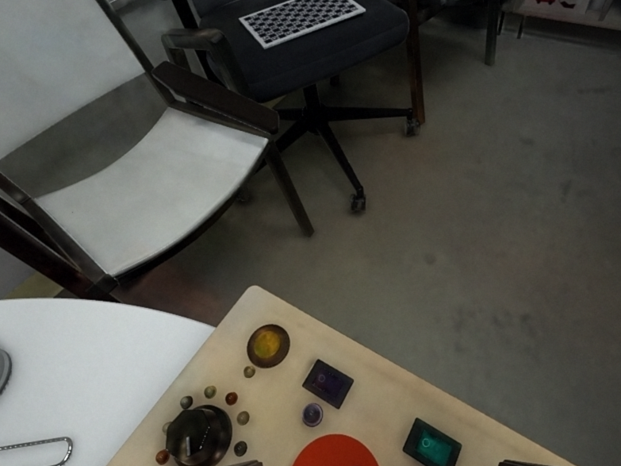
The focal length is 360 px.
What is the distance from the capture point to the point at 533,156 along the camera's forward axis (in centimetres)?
119.3

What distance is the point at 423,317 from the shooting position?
950 millimetres

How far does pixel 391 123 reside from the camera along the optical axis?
1.426 metres

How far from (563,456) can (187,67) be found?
125.2 centimetres

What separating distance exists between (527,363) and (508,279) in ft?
0.750

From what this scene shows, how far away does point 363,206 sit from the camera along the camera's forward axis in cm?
115.6

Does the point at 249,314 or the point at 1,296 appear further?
the point at 1,296

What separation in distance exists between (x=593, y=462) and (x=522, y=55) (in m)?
1.575

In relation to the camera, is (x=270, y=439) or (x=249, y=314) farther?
(x=249, y=314)

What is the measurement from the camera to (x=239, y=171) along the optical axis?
78.5cm

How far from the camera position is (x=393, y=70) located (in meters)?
1.637

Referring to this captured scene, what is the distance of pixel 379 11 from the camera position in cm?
94.2

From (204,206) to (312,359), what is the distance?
63.2 centimetres

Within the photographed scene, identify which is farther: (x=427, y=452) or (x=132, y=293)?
(x=132, y=293)

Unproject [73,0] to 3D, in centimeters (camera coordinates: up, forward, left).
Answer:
(52.7, 85.8, 53.1)

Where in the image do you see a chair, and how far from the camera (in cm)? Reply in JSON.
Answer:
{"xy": [24, 21], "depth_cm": 82.9}

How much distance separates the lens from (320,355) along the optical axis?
0.186m

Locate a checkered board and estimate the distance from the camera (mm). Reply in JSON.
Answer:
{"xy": [283, 29], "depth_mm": 943}

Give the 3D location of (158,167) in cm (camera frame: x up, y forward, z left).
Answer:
(16.1, 91.9, 36.8)
